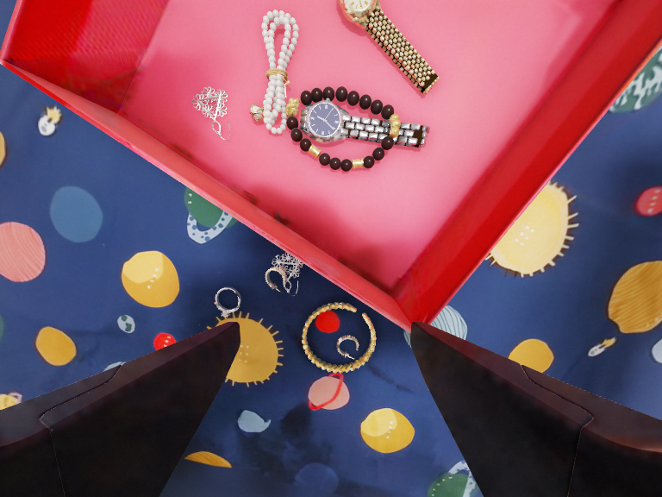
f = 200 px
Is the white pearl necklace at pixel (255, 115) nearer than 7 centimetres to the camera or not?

No

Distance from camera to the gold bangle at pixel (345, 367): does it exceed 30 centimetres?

No

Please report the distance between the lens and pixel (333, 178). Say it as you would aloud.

Fourteen centimetres

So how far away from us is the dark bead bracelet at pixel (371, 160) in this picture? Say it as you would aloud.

Thirteen centimetres

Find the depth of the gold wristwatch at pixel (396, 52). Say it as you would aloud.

Twelve centimetres

